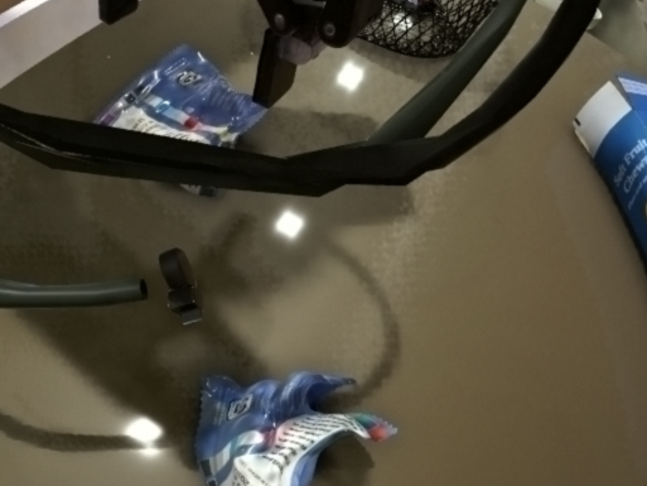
Query: What depth would a depth sensor at the camera report for the black basket at pixel x=448, y=51? (in mm) Answer in JSON.
Result: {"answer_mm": 357}
Query: Out of the spot at x=61, y=203 and the crumpled sachet at pixel x=275, y=458, which is closer in? Answer in JSON.
Result: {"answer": "crumpled sachet at pixel x=275, y=458"}
Query: In this picture, how far from the camera is the spot at x=336, y=359? (in mm) Answer in JSON.
Result: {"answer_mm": 199}
